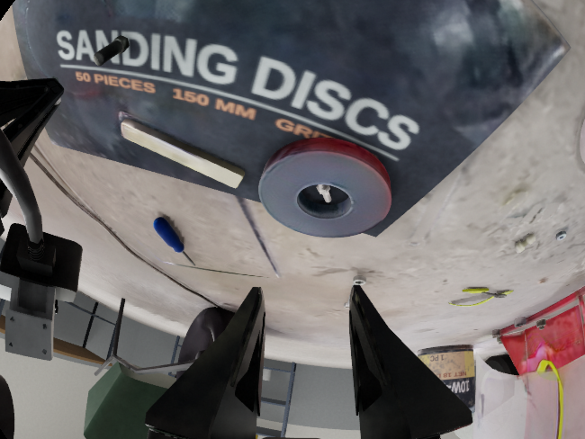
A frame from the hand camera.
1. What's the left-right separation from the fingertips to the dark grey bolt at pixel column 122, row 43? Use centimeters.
10.7 cm left
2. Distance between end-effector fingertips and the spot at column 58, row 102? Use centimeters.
19.5 cm
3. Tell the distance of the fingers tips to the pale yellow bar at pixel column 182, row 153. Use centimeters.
13.6 cm
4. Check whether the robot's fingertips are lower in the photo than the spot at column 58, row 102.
yes
